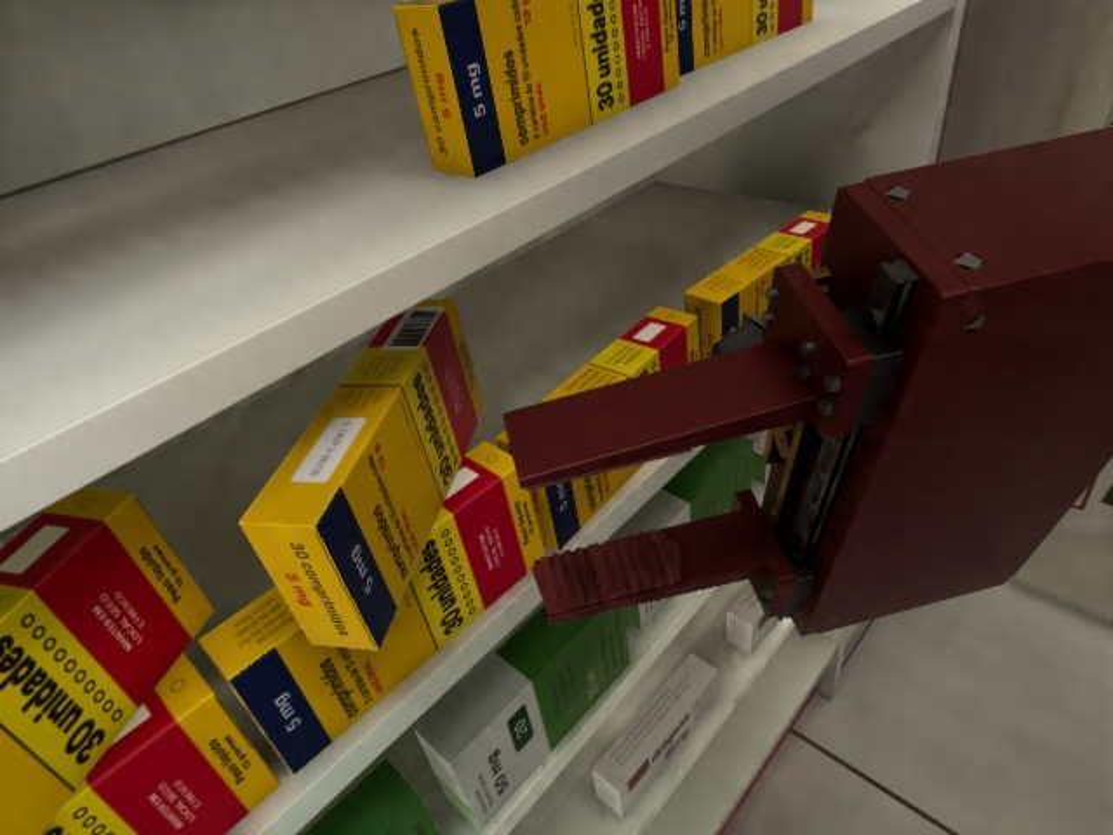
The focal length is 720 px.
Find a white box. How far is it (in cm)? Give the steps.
Pixel: (691, 701)
Opposite edges: (601, 800), (710, 664)
Size in pixels = √((710 − 601)² + (800 − 664)²) = 174 px
True size ≈ 12.4 cm
Depth = focal length × true size / size in pixels = 720 × 12.4 / 174 = 51.3 cm
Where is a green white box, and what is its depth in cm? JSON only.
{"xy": [506, 689], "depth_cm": 33.5}
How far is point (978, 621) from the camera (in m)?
0.93
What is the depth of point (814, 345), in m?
0.17
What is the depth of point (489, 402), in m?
0.40
